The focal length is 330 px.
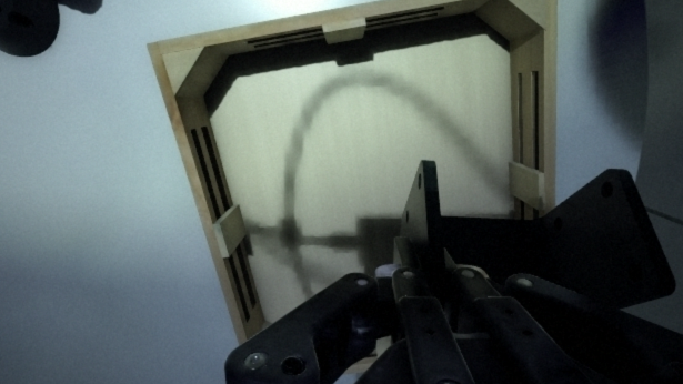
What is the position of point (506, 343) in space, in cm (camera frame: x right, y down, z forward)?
(4.1, 3.8, 8.3)

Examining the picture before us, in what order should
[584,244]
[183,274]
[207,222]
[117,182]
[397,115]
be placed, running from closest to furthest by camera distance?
[584,244] → [207,222] → [397,115] → [117,182] → [183,274]

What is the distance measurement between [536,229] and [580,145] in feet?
0.502

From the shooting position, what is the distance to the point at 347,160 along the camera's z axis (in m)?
0.303

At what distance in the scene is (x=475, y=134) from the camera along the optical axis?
295 mm

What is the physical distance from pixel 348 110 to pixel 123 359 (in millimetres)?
360

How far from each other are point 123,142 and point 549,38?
1.151ft

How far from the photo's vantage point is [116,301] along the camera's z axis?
0.349 metres

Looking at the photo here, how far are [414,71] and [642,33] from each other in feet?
0.616

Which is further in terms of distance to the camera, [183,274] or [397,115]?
[183,274]

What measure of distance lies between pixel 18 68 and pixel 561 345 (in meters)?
0.420

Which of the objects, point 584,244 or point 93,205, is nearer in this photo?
point 584,244

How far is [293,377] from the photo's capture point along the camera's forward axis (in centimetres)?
7.7

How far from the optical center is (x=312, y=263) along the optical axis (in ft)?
1.090

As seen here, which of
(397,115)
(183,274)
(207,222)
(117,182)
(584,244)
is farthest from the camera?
(183,274)

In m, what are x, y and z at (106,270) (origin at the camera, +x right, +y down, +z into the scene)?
(-0.236, 0.079, 0.339)

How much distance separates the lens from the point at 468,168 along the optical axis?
0.994ft

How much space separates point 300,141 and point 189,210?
4.98 inches

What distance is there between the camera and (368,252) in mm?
328

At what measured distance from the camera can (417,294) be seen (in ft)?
0.358

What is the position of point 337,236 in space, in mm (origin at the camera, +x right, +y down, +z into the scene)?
(-4, 44, 324)

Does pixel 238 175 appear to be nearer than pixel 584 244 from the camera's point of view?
No

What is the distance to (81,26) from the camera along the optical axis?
0.911 ft
